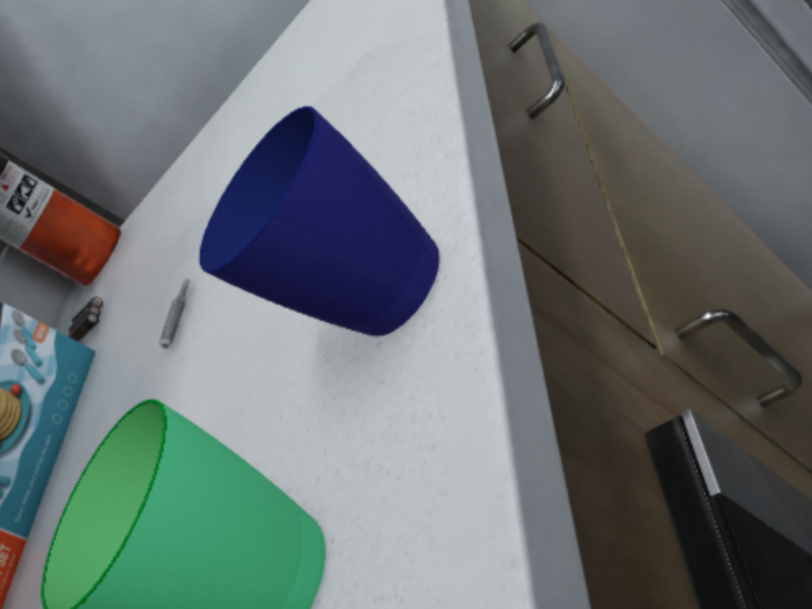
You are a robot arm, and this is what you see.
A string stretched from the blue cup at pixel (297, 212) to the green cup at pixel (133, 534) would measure 12 centimeters.
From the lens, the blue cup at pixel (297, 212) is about 27 centimeters away.
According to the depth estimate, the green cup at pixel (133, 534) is 23 centimeters from the camera.
